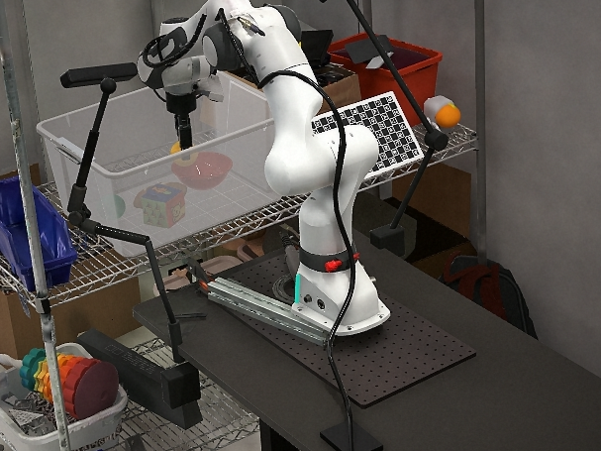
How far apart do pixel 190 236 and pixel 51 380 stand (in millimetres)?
487

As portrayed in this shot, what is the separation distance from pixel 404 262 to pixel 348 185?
17.85 inches

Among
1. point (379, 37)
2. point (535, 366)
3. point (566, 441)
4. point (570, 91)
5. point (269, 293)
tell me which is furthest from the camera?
point (379, 37)

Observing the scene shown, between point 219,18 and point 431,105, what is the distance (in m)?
1.066

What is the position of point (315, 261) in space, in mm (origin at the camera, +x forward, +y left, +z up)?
(3355, -31, -75)

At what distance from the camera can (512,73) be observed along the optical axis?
4.260m

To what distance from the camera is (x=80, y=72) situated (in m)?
3.277

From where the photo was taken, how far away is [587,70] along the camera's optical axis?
3.989 m

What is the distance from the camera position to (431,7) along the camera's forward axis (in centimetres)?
449.5

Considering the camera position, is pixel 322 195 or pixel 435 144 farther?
pixel 435 144

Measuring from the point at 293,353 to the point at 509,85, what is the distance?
1.258 meters

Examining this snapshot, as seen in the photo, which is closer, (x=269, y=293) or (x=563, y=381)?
(x=563, y=381)

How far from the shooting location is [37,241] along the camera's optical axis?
3.631m

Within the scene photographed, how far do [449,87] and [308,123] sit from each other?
4.437ft

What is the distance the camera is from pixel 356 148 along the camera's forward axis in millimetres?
3283

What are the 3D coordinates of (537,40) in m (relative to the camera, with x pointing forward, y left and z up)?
(4.127, -0.609, 0.477)

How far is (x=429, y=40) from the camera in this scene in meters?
4.551

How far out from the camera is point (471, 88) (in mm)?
4441

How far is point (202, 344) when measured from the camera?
3438mm

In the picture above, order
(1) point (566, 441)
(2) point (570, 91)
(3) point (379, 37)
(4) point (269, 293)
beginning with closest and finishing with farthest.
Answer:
1. (1) point (566, 441)
2. (4) point (269, 293)
3. (2) point (570, 91)
4. (3) point (379, 37)

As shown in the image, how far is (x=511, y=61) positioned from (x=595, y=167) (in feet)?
1.262

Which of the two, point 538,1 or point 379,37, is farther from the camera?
point 379,37

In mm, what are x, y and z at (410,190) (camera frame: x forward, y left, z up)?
(3734, -256, 81)
